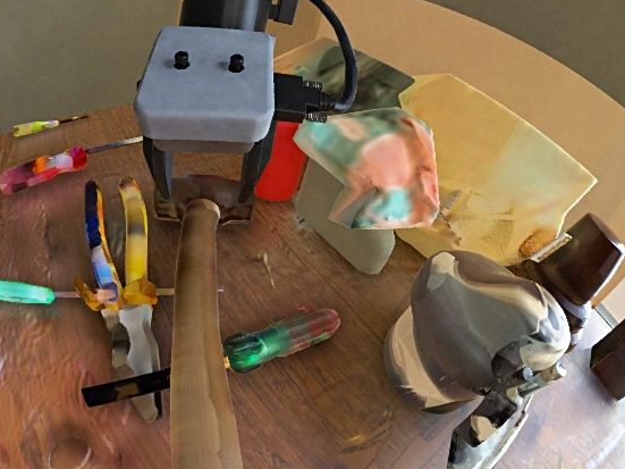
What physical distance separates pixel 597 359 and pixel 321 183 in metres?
0.393

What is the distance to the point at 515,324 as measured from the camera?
140mm

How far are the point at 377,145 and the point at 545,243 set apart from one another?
0.174 meters

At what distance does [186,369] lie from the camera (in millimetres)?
120

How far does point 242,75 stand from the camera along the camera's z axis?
3.90 inches

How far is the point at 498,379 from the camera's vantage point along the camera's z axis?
0.426 feet

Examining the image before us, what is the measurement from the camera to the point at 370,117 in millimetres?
225

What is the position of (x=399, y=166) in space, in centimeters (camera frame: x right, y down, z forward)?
(6.0, -4.6, 20.5)

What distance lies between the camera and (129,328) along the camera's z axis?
0.159 meters

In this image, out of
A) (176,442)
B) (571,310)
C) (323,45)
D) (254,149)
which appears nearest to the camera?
(176,442)

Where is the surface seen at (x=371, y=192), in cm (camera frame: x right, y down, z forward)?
(3.8, -2.7, 19.9)

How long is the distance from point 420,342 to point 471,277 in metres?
0.052

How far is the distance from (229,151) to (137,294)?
120 mm

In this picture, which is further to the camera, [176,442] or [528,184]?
[528,184]

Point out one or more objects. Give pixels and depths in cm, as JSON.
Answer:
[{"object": "brown sledge hammer", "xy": [210, 407], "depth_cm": 10.8}, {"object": "green-red screwdriver", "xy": [295, 328], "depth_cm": 18.7}, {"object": "green screwdriver", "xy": [5, 292], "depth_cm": 13.8}, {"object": "multicolored screwdriver", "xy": [58, 165], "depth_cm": 23.3}, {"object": "yellow blue pliers", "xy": [127, 360], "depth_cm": 14.6}]

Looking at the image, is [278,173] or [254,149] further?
[278,173]

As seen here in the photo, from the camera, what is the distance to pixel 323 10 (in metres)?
0.139

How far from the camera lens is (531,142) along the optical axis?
0.206 meters
